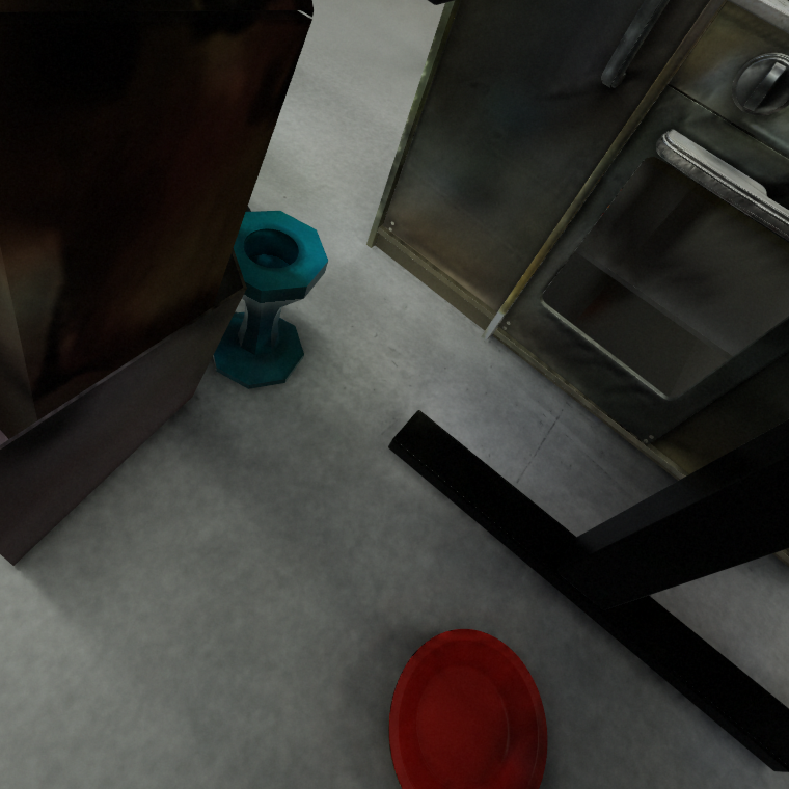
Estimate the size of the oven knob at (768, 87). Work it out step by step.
True size ≈ 4.9 cm
Opposite edges: (748, 67), (784, 103)
Apparent size = √((784 − 748)² + (103 − 67)²) = 51 px
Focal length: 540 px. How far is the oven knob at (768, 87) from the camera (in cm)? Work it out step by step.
Distance = focal length × true size ÷ apparent size = 540 × 4.9 ÷ 51 = 51.9 cm
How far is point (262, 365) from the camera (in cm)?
76.2
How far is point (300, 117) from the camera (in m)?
1.180
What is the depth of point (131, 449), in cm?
65.1
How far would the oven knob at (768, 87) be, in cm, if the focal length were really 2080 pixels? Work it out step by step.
Distance = focal length × true size ÷ apparent size = 2080 × 4.9 ÷ 51 = 199.8 cm
